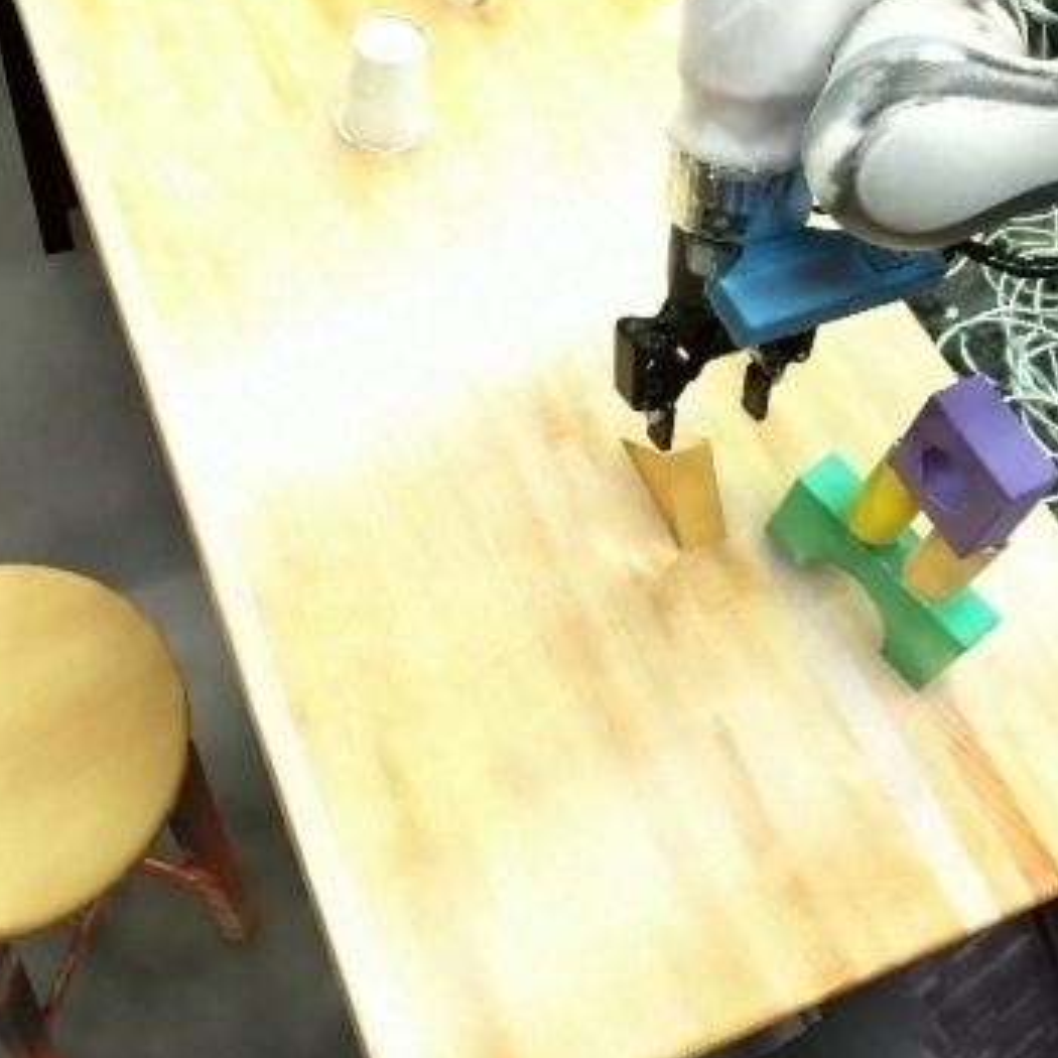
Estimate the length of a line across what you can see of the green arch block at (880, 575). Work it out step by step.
Physical span ≈ 14.9 cm
Endpoints: (792, 486), (960, 655)
Span in the image = √((960 − 792)² + (655 − 486)²) = 238 px
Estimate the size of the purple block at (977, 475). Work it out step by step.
Physical span ≈ 8.8 cm
Endpoints: (923, 405), (1018, 526)
Span in the image = √((1018 − 923)² + (526 − 405)²) = 154 px
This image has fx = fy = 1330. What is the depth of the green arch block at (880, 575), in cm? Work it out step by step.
Distance from the camera = focal length × physical span / span in the image = 1330 × 14.9 / 238 = 83.3 cm
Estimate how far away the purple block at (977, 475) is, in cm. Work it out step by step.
Distance from the camera = focal length × physical span / span in the image = 1330 × 8.8 / 154 = 76.0 cm
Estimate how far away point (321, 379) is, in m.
0.972
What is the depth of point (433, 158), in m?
1.101
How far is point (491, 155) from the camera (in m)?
1.110
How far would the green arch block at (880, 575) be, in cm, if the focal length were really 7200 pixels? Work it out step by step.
Distance from the camera = focal length × physical span / span in the image = 7200 × 14.9 / 238 = 450.8 cm
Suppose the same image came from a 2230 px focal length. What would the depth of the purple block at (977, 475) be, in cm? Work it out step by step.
Distance from the camera = focal length × physical span / span in the image = 2230 × 8.8 / 154 = 127.4 cm
